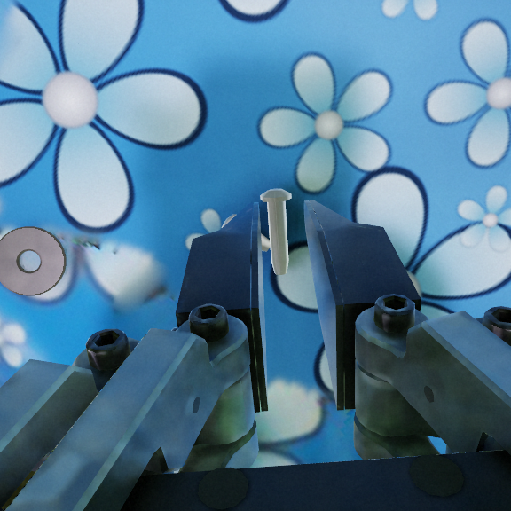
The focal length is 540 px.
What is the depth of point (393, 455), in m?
0.073
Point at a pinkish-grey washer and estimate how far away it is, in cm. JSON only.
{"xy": [43, 247], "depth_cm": 14.5}
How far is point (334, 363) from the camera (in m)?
0.088
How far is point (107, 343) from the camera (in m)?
0.070
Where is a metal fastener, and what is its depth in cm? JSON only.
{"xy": [279, 241], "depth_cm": 14.6}
